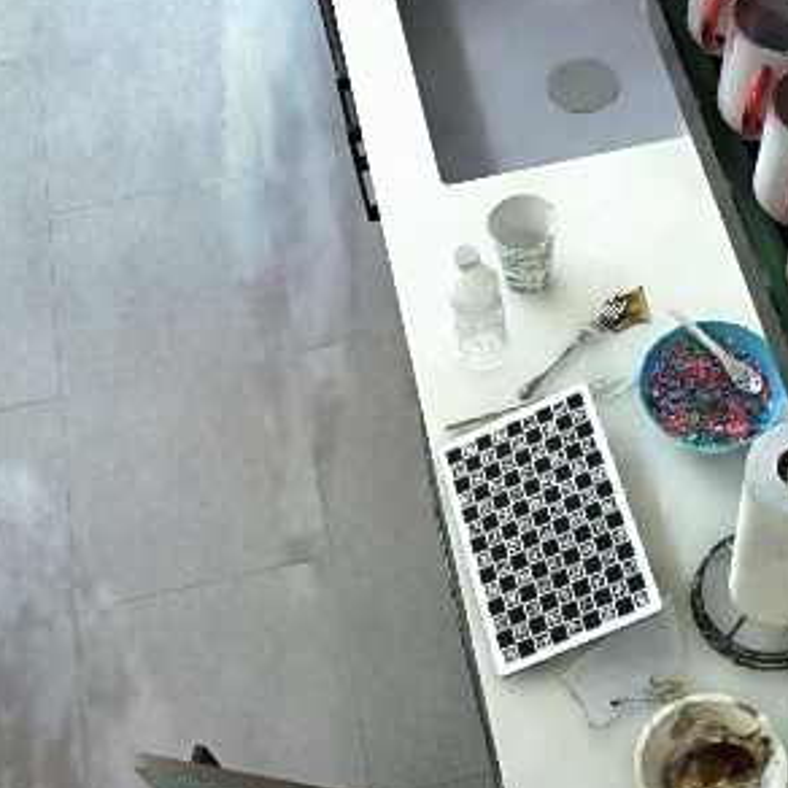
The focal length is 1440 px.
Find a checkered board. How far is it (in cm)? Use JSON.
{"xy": [554, 600], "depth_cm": 159.1}
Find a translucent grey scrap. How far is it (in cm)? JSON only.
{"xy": [632, 676], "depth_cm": 157.9}
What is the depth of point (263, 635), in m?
2.54
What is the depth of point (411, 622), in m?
2.54
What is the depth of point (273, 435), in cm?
274.2
